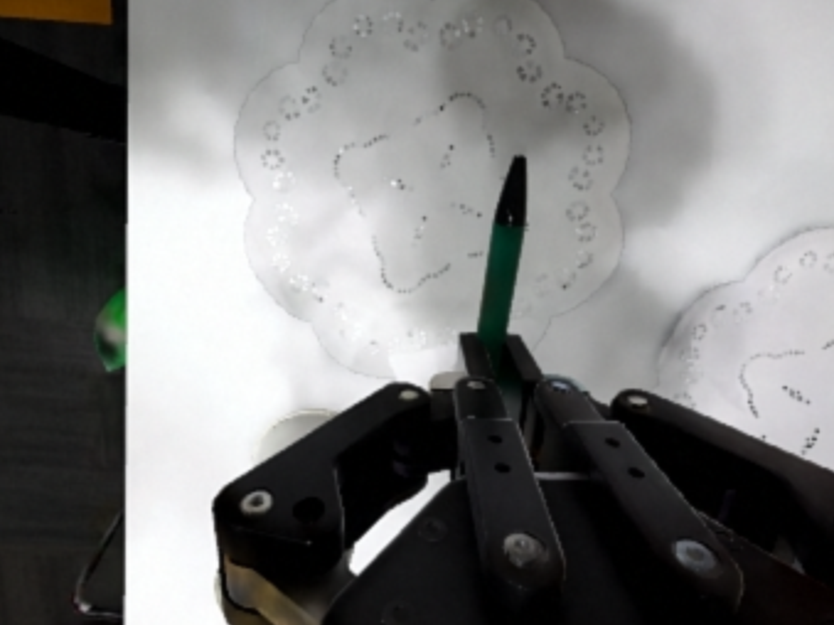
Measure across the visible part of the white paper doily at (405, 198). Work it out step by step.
Real size ≈ 23.4 cm
Edge pixels: (285, 310), (565, 52)
Apparent size = √((565 − 285)² + (310 − 52)²) = 381 px
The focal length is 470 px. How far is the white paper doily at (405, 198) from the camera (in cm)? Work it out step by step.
Distance from the camera = focal length × real size ÷ apparent size = 470 × 23.4 ÷ 381 = 28.9 cm
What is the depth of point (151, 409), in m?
0.326
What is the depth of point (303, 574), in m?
0.079
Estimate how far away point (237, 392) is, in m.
0.324
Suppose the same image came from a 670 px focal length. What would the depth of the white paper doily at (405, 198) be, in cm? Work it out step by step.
Distance from the camera = focal length × real size ÷ apparent size = 670 × 23.4 ÷ 381 = 41.1 cm
